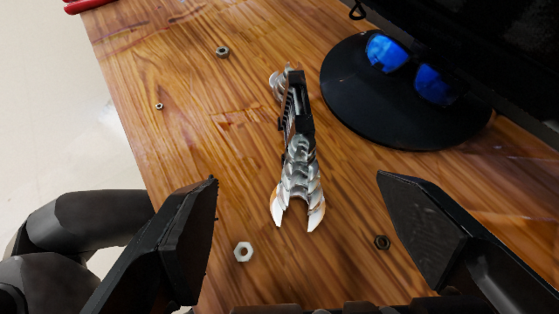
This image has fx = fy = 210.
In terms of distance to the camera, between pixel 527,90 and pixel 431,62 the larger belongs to pixel 431,62.
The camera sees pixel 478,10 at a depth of 172 millimetres.
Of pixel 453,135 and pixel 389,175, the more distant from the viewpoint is pixel 453,135.
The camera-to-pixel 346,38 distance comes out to 306 millimetres.
